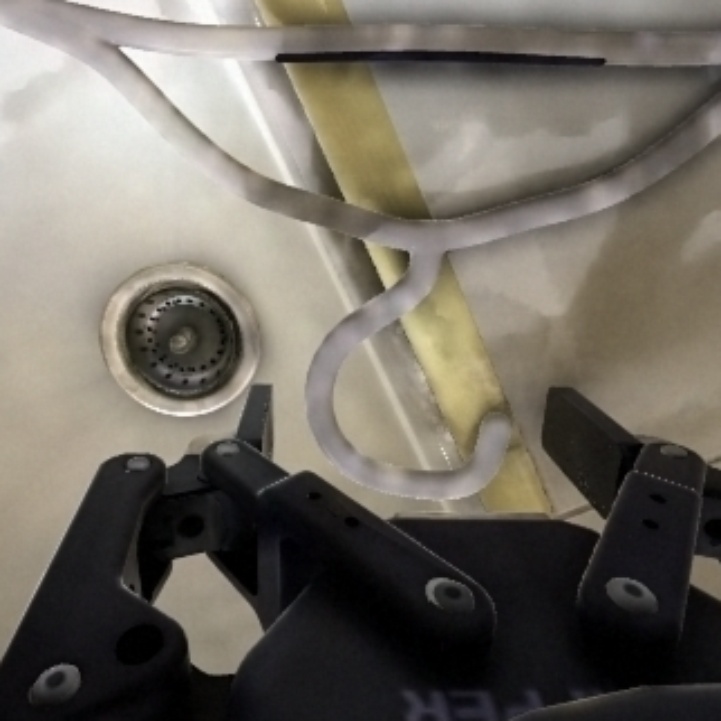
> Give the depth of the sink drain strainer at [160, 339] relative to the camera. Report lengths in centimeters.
36.1
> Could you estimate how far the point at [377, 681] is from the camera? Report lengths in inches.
2.7
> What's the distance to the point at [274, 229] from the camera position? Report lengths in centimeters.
31.2
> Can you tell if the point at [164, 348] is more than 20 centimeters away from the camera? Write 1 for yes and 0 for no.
1
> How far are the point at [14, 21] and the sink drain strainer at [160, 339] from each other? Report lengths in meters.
0.263
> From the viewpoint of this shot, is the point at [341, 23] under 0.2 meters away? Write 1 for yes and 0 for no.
1
